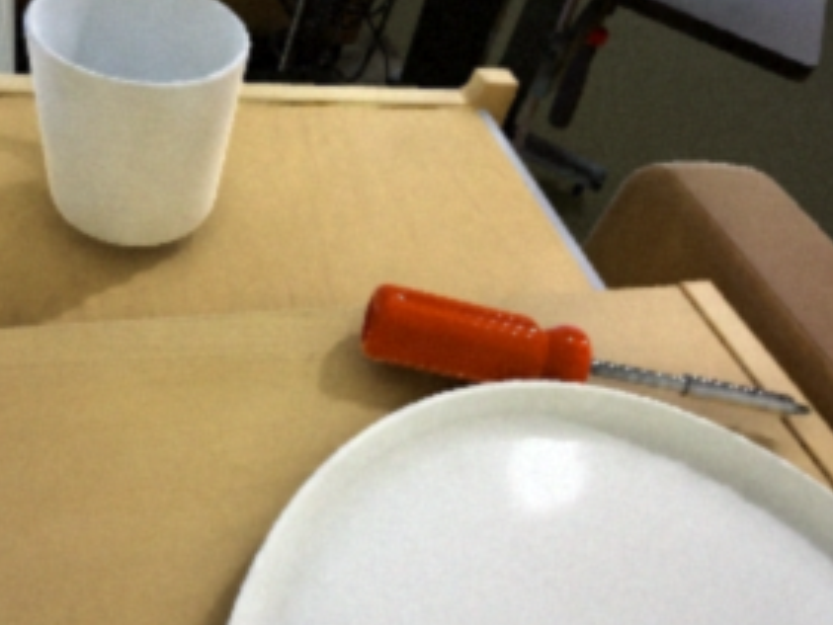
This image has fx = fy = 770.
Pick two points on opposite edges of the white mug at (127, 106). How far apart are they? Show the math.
Real size: about 8.4 cm
Edges: (33, 85), (231, 131)
Size in pixels = sqrt((231 - 33)^2 + (131 - 85)^2) = 203 px
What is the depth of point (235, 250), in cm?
38.9
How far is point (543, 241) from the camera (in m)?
0.447
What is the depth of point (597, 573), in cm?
25.3
